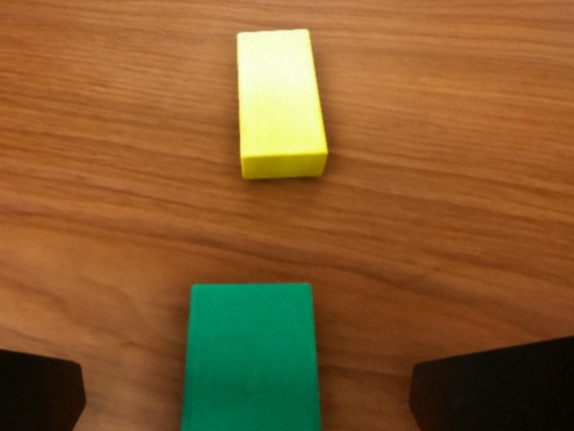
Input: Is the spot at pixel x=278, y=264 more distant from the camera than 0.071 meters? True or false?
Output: true
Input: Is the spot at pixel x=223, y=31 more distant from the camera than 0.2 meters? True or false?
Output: false
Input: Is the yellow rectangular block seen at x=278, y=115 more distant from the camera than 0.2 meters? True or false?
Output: false
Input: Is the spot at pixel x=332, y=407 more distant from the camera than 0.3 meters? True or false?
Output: false
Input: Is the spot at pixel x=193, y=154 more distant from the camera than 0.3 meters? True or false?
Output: false
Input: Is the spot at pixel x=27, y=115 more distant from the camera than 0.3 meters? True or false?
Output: false
